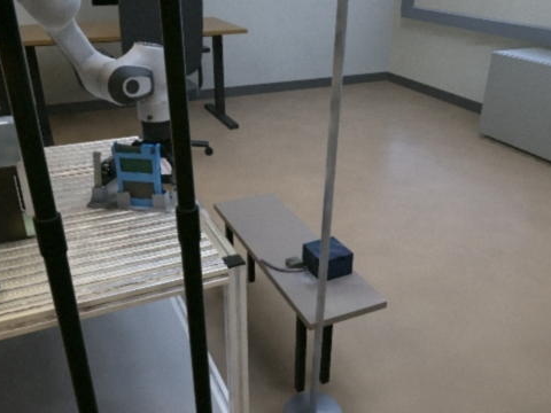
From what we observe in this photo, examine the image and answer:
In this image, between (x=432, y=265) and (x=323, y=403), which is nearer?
(x=323, y=403)

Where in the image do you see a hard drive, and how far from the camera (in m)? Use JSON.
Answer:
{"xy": [142, 177], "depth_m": 1.291}

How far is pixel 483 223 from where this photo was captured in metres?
2.676

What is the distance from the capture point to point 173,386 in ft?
4.850

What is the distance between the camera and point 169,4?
0.737m

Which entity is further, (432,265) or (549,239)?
(549,239)

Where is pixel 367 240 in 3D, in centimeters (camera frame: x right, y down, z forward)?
(44.1, 16.2, 251.3)

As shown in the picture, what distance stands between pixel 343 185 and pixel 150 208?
1912 mm

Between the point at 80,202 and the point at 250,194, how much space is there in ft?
5.410

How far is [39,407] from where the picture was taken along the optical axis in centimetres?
140.8

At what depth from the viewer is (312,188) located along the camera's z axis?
9.986 feet

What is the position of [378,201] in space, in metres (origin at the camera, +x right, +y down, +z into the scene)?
(0.566, -0.028, 2.898)

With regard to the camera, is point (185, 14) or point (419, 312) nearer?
point (419, 312)

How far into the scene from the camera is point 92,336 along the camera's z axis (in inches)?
65.47

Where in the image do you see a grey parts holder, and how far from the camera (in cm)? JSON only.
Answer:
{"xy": [102, 201], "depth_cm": 134.2}

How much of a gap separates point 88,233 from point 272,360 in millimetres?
840

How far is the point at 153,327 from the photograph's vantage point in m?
1.704

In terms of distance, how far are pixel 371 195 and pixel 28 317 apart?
2255 millimetres

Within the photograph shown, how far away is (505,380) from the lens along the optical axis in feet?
5.588
